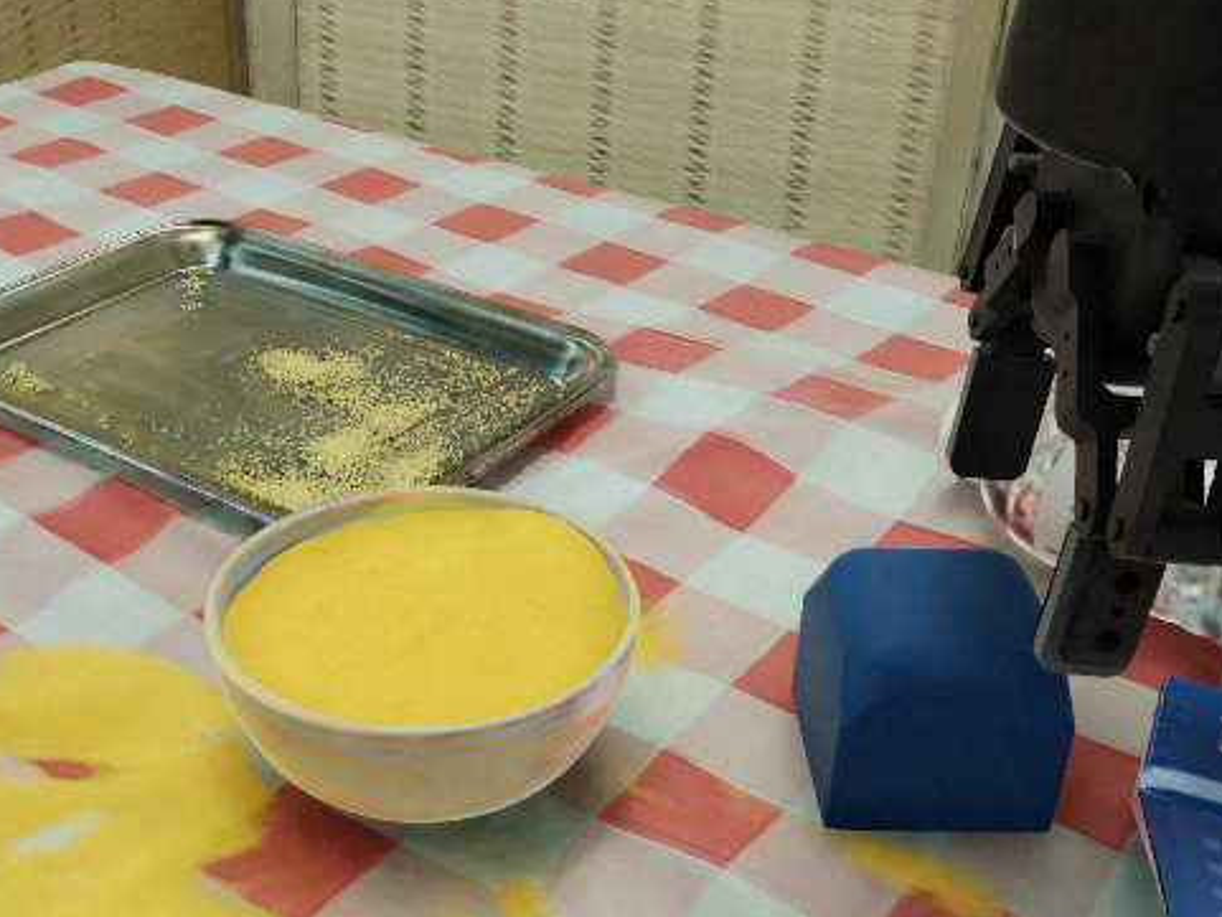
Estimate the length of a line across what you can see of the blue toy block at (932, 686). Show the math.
Actual size ≈ 7.7 cm
Edges: (932, 546), (932, 830)
Size in the image = 830 − 546 = 284 px
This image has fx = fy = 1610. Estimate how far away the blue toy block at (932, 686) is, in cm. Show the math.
Depth = focal length × actual size ÷ size in the image = 1610 × 7.7 ÷ 284 = 43.7 cm
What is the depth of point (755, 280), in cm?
74.3
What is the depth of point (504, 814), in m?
0.431
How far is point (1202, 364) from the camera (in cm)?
31.4
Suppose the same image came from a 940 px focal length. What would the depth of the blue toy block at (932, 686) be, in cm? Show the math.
Depth = focal length × actual size ÷ size in the image = 940 × 7.7 ÷ 284 = 25.5 cm
